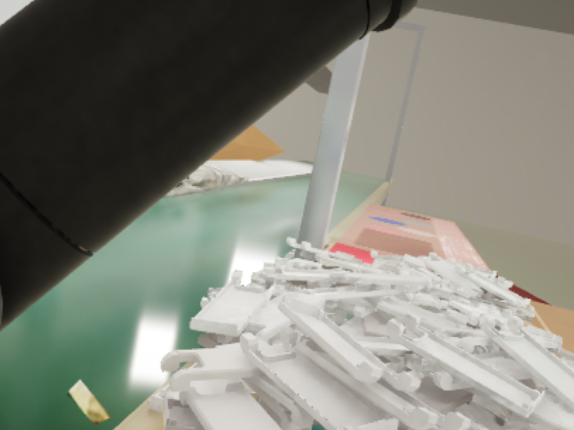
<question>Compute the norm of the vector from the spot at x=191, y=2 to the spot at x=47, y=255. (in millimetres)</question>
<answer>About 86 mm.</answer>
<question>Compute the norm of the vector from the spot at x=55, y=332 to the spot at x=145, y=20. (in millimetres)</question>
<answer>About 452 mm.</answer>
<question>Compute the norm of the vector from the spot at x=258, y=250 to the spot at x=107, y=181. (in millimetres)</question>
<answer>About 976 mm.</answer>
<question>How far back from the lens is the spot at x=258, y=250 in millimetres?</question>
<answer>It's 1168 mm away.</answer>
<question>How far is the spot at x=107, y=181 from where the picture was taken in millimetres?</question>
<answer>Close to 195 mm.</answer>
<question>What depth does the camera see the spot at x=55, y=332 at in millimetres?</question>
<answer>I'd estimate 578 mm.</answer>
<question>Depth reading at the spot at x=498, y=323 in millimetres?</question>
<answer>Somewhere near 586 mm.</answer>
